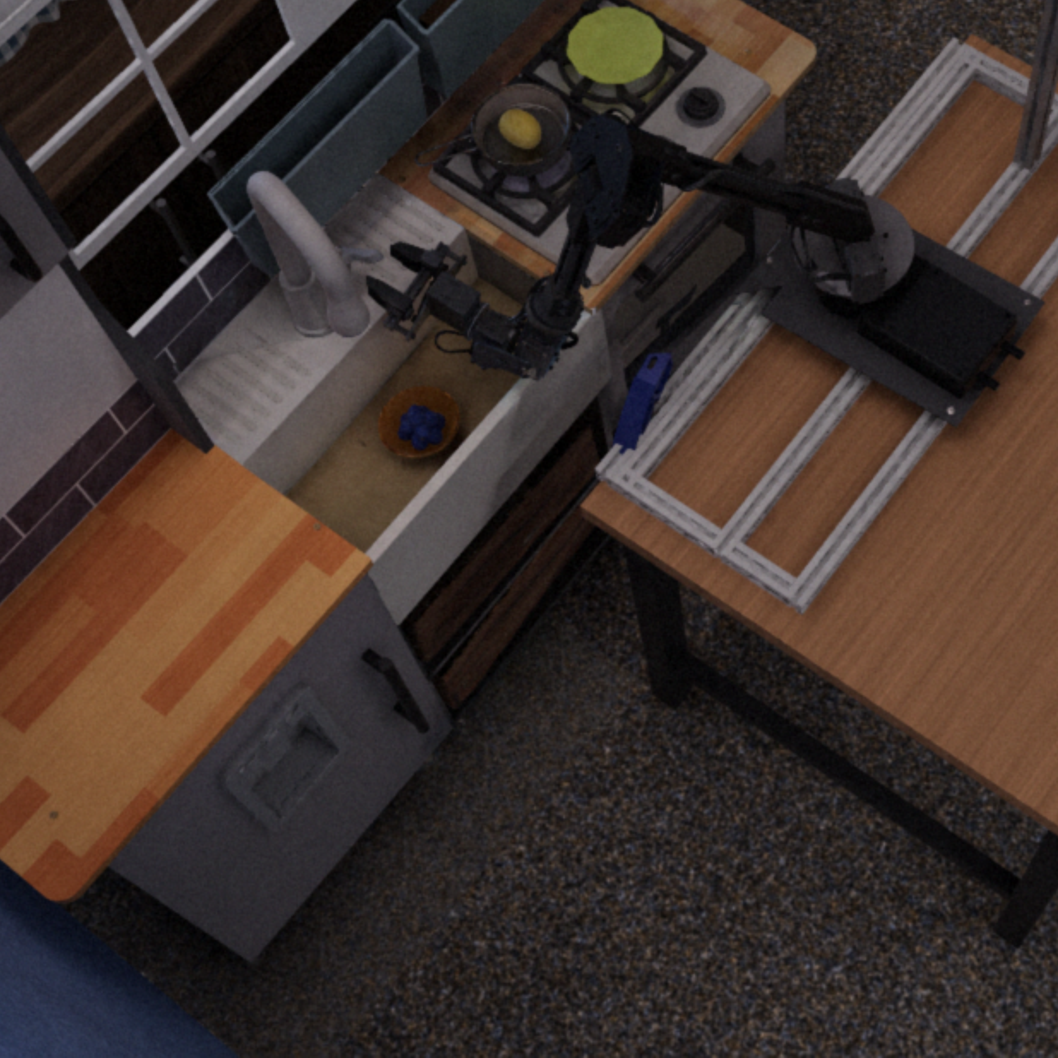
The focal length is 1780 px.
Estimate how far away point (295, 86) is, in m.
1.84
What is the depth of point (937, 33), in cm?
249.8
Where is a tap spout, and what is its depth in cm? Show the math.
Location: (305, 240)
Endpoints: (256, 173), (354, 336)
Span in pixels = √((354 − 256)² + (336 − 173)²) = 190 px
Physical span ≈ 15.8 cm
Depth = focal length × physical span / span in pixels = 1780 × 15.8 / 190 = 148.0 cm
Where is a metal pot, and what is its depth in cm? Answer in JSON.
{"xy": [507, 154], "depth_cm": 175.0}
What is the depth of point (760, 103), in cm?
180.3
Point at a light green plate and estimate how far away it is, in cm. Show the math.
Location: (634, 48)
Endpoints: (568, 45), (662, 45)
Span in pixels = 662 − 568 = 94 px
Physical span ≈ 9.4 cm
Depth = focal length × physical span / span in pixels = 1780 × 9.4 / 94 = 178.0 cm
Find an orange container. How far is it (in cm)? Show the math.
Location: (392, 420)
Endpoints: (378, 421), (460, 421)
Span in pixels = 460 − 378 = 82 px
Physical span ≈ 8.1 cm
Depth = focal length × physical span / span in pixels = 1780 × 8.1 / 82 = 175.8 cm
